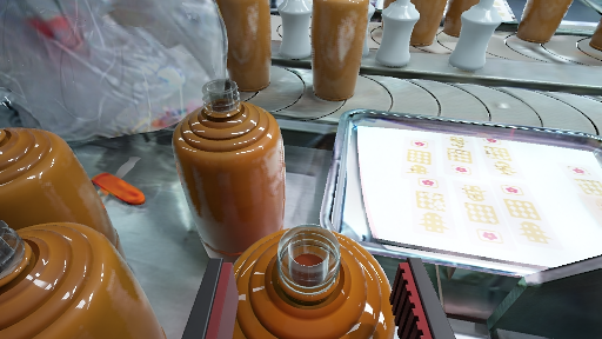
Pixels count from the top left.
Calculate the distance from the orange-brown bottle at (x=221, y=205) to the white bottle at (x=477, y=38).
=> 23 in
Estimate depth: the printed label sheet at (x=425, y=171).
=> 15 in
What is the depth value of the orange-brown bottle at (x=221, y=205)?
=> 10 in
